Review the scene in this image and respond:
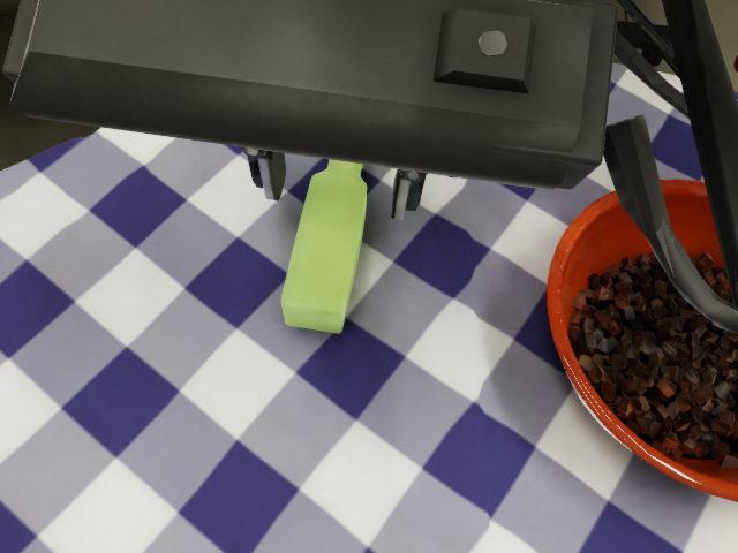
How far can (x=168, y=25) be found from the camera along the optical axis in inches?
5.06

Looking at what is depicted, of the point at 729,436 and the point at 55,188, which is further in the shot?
the point at 55,188

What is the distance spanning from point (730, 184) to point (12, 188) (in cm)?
37.2

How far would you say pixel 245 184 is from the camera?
372 millimetres

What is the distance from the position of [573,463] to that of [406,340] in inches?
4.14

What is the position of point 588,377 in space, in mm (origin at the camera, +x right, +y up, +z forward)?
(112, -51, 308)

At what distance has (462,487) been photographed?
0.295 meters

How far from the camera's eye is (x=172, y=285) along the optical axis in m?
0.338

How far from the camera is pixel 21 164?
369mm

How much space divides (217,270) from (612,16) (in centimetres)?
25.9

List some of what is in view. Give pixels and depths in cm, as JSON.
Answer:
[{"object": "red bowl", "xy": [603, 243], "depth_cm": 33.2}]

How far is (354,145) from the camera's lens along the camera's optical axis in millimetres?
132

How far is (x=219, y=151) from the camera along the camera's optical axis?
38.3cm

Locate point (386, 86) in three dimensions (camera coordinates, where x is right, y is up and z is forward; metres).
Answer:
(0.004, 0.040, 0.126)

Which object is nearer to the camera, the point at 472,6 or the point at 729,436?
the point at 472,6

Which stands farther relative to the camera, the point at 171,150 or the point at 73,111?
the point at 171,150

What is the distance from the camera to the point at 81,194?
36.3cm

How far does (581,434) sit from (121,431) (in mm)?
233
